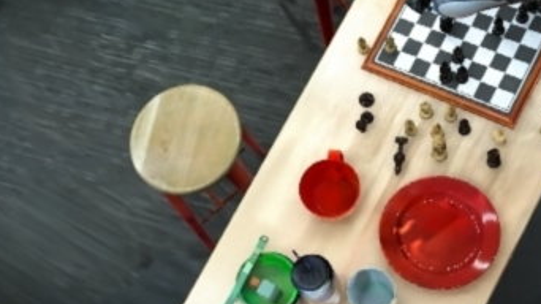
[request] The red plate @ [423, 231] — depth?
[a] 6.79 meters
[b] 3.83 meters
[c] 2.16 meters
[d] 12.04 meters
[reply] c
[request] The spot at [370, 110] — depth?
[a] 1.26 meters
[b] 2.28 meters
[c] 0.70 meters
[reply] b
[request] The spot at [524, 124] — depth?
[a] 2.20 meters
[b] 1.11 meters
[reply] a
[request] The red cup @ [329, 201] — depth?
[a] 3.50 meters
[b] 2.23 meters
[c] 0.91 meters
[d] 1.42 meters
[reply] b
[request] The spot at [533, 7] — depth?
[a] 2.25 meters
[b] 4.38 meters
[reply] a
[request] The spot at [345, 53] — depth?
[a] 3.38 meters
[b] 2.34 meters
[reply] b
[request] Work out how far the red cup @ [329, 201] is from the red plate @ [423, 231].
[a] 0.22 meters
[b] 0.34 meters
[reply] a
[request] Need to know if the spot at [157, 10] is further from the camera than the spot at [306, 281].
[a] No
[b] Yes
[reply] b
